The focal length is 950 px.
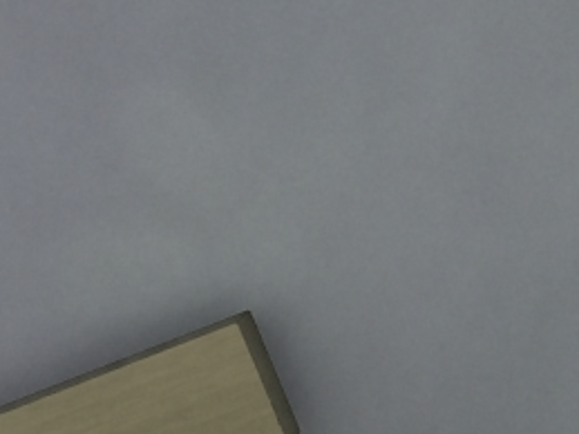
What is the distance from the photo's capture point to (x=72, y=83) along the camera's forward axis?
0.565ft

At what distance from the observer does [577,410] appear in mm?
166

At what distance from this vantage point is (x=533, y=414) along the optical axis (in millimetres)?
167

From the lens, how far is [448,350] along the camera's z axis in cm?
16.8

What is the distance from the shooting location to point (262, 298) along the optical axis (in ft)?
0.560

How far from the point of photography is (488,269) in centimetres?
16.6

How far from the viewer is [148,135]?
0.562ft

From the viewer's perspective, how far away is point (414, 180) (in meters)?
0.167

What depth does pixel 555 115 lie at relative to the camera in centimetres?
16.4
